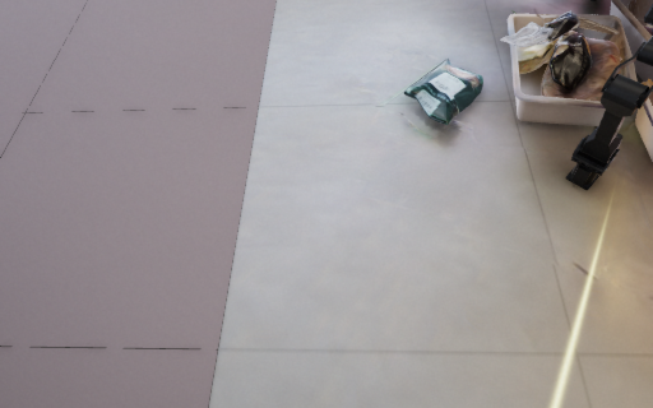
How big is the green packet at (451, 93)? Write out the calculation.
Actual size ~ 17.3 cm
Endpoints: (429, 71), (466, 108)
Size in pixels = sqrt((466 - 429)**2 + (108 - 71)**2) = 52 px
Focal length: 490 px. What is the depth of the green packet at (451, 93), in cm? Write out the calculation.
Distance = focal length * actual size / size in pixels = 490 * 17.3 / 52 = 163.0 cm
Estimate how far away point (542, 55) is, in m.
1.485
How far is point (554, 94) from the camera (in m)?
1.412
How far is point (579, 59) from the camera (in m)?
1.402
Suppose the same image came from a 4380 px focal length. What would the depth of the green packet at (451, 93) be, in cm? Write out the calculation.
Distance = focal length * actual size / size in pixels = 4380 * 17.3 / 52 = 1457.2 cm
